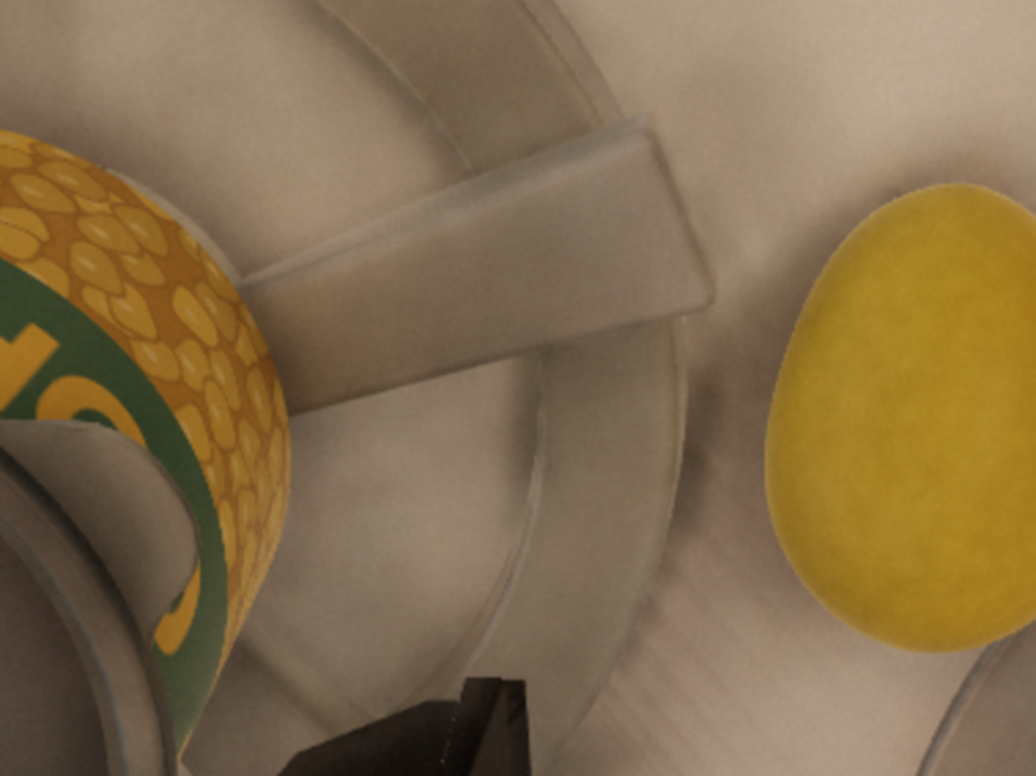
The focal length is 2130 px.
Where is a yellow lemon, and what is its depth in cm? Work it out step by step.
Pixel: (914, 344)
Endpoints: (938, 184), (938, 651)
Size in the image = 651 - 184 = 467 px
True size ≈ 4.3 cm
Distance = focal length * true size / size in the image = 2130 * 4.3 / 467 = 19.6 cm
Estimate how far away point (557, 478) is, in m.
0.21
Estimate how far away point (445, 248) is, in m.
0.19
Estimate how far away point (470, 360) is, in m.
0.19
